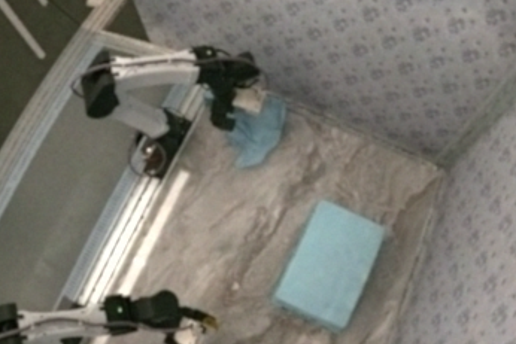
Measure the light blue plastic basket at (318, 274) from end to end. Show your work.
Real size ~ 29.3 cm
Edge pixels: (304, 319), (353, 213)
Size in pixels = sqrt((353 - 304)**2 + (319 - 213)**2) = 117 px
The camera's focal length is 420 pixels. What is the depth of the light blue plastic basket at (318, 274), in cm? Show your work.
Distance = focal length * real size / size in pixels = 420 * 29.3 / 117 = 105.2 cm
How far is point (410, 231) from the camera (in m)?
1.049
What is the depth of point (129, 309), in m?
0.856
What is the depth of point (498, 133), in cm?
78.8
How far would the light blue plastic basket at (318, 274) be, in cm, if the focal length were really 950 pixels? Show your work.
Distance = focal length * real size / size in pixels = 950 * 29.3 / 117 = 237.9 cm
